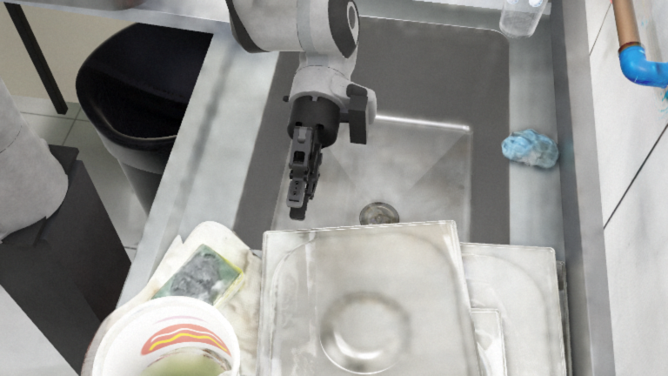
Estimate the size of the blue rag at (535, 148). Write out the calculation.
Real size: about 8.7 cm
Edge pixels: (503, 140), (560, 155)
Size in the image = sqrt((560 - 503)^2 + (155 - 140)^2) = 59 px
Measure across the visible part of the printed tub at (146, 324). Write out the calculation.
Real size: about 14.1 cm
Edge pixels: (104, 335), (236, 335)
Size in the image = 236 - 104 = 132 px
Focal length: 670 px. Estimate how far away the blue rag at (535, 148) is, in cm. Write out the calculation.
Depth = focal length * real size / size in the image = 670 * 8.7 / 59 = 98.8 cm
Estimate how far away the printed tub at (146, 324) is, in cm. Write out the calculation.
Depth = focal length * real size / size in the image = 670 * 14.1 / 132 = 71.6 cm
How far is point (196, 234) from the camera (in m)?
0.94
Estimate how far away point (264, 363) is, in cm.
80.8
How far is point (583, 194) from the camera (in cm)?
90.4
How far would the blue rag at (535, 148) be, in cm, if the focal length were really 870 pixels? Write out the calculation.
Depth = focal length * real size / size in the image = 870 * 8.7 / 59 = 128.3 cm
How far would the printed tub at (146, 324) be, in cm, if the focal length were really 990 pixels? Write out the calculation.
Depth = focal length * real size / size in the image = 990 * 14.1 / 132 = 105.8 cm
